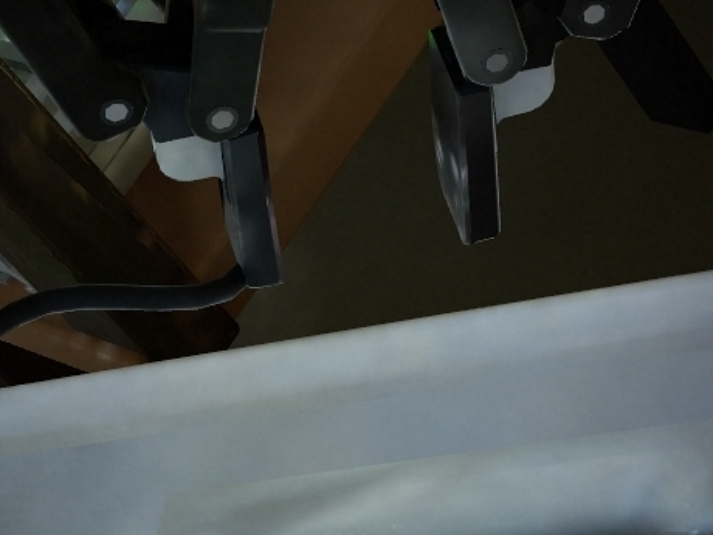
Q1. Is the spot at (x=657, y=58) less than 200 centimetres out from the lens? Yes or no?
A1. yes

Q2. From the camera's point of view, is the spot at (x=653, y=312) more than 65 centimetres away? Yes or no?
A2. yes

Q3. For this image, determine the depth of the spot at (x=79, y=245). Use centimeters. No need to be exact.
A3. 101 centimetres

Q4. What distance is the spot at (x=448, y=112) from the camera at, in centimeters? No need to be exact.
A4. 57 centimetres

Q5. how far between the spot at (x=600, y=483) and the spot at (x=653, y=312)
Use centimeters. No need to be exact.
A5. 5 centimetres

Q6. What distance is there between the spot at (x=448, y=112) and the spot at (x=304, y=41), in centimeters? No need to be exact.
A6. 54 centimetres

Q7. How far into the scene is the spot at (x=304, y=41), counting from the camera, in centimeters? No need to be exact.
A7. 110 centimetres

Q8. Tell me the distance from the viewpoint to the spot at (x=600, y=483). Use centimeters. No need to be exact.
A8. 81 centimetres

